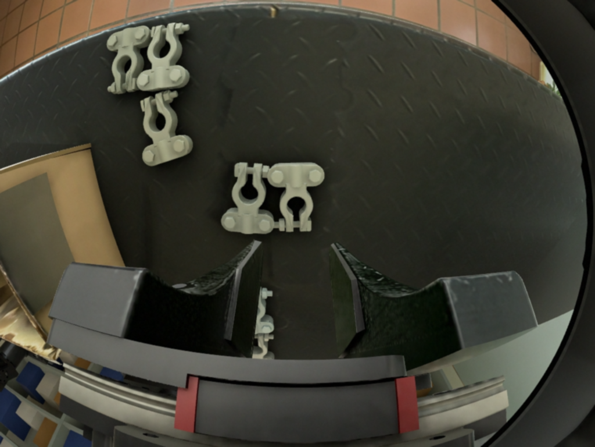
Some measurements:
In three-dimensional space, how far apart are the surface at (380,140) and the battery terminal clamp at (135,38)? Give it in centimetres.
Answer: About 24.1 cm.
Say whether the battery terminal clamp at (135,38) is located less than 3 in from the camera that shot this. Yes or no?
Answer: No.
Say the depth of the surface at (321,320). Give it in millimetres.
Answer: About 293 mm.
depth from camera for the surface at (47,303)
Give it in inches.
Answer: About 5.0 in.
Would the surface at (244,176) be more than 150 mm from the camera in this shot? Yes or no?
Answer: Yes.
